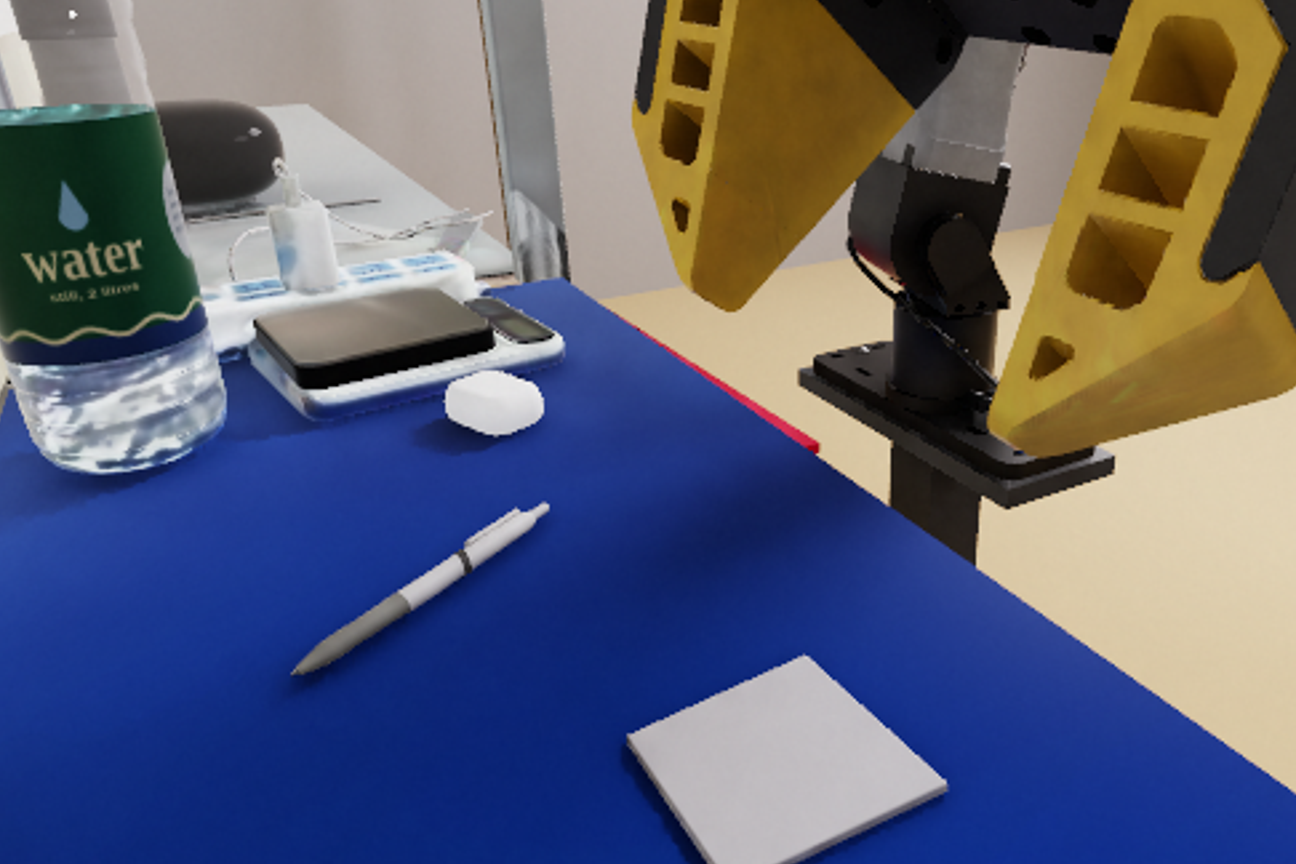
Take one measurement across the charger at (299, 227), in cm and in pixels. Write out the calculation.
Actual span: about 8.2 cm
Edge pixels: (289, 176), (311, 287)
Span in pixels = sqrt((311 - 289)^2 + (287 - 176)^2) = 113 px
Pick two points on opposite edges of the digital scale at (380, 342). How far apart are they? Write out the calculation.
Actual span: about 19.1 cm
Edge pixels: (261, 372), (543, 325)
Span in pixels = sqrt((543 - 261)^2 + (372 - 325)^2) = 286 px
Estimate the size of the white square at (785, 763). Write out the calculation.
Actual span: about 8.0 cm
Edge pixels: (677, 815), (879, 720)
Span in pixels = sqrt((879 - 677)^2 + (815 - 720)^2) = 223 px
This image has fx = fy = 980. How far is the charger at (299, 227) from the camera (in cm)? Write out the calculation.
Distance = focal length * actual span / span in pixels = 980 * 8.2 / 113 = 71.1 cm
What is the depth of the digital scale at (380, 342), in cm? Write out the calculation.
Distance = focal length * actual span / span in pixels = 980 * 19.1 / 286 = 65.4 cm
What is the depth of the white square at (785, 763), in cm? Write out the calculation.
Distance = focal length * actual span / span in pixels = 980 * 8.0 / 223 = 35.2 cm
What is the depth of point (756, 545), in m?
0.470
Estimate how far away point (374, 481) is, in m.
0.540
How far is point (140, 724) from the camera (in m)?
0.362
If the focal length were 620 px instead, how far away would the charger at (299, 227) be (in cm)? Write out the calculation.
Distance = focal length * actual span / span in pixels = 620 * 8.2 / 113 = 45.0 cm
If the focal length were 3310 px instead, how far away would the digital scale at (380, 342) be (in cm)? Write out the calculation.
Distance = focal length * actual span / span in pixels = 3310 * 19.1 / 286 = 221.1 cm
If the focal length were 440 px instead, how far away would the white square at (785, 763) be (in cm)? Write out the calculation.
Distance = focal length * actual span / span in pixels = 440 * 8.0 / 223 = 15.8 cm
